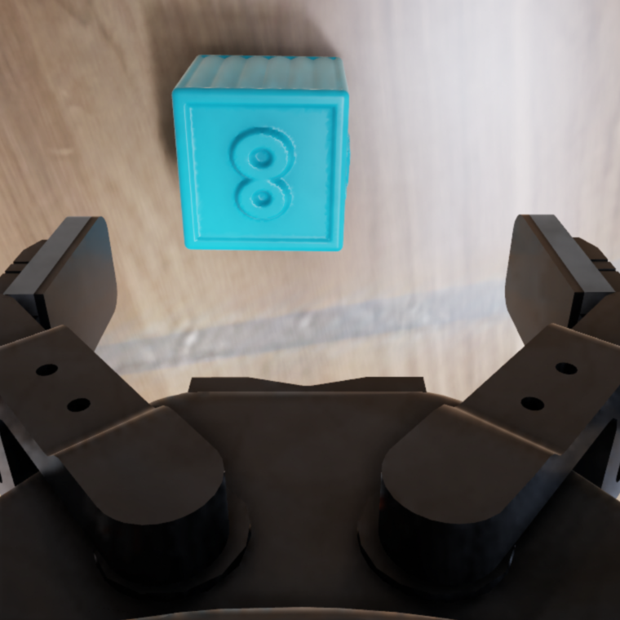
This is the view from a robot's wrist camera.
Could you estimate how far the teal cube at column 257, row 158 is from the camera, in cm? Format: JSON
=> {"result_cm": 22.2}
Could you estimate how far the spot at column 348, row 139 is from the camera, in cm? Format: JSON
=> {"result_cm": 23.6}
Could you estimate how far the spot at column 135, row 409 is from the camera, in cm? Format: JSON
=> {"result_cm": 7.7}
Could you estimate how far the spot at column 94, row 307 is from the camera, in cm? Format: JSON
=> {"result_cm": 13.8}
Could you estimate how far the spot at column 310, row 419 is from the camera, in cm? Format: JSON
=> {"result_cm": 8.4}
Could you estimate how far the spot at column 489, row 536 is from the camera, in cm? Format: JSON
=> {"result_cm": 6.0}
